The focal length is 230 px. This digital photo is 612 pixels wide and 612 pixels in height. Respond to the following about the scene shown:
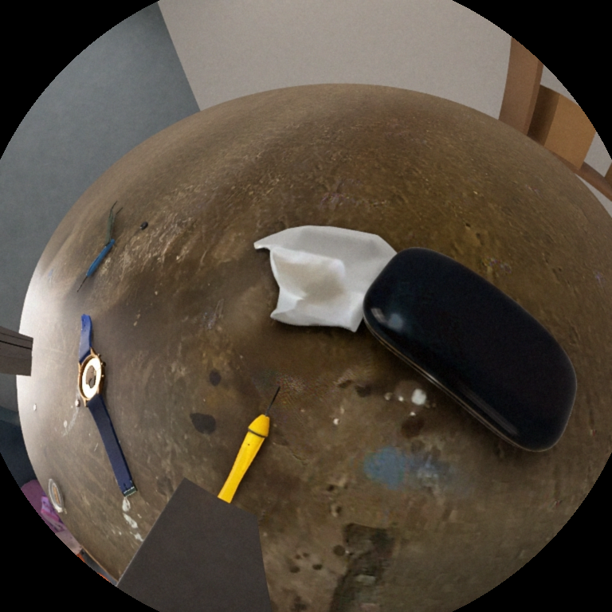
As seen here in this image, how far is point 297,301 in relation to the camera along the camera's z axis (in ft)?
0.409

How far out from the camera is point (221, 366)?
123 millimetres

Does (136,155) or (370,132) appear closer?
(370,132)

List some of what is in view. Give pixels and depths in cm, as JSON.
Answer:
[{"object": "white tissue", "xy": [311, 284], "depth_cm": 13.8}, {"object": "glossy black case", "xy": [441, 330], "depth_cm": 8.4}, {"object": "watch", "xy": [94, 373], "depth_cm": 12.6}, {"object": "yellow screwdriver", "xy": [248, 448], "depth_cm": 9.2}]

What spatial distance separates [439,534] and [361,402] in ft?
0.287

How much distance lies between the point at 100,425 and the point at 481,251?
0.990 feet

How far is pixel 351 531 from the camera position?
72 mm

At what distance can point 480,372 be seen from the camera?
0.239ft

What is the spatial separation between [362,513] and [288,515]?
0.035 m

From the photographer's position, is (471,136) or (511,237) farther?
(471,136)

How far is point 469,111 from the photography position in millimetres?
296

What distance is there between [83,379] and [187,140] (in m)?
0.475

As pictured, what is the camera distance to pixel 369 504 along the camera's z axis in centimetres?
7.8

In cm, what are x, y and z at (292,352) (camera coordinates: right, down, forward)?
(-0.7, 2.5, 12.2)

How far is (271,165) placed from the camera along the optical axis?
221mm

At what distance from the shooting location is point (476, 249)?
131 millimetres

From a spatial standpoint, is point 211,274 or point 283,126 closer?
point 211,274

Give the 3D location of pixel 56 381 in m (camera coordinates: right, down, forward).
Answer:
(-0.258, 0.078, 0.133)
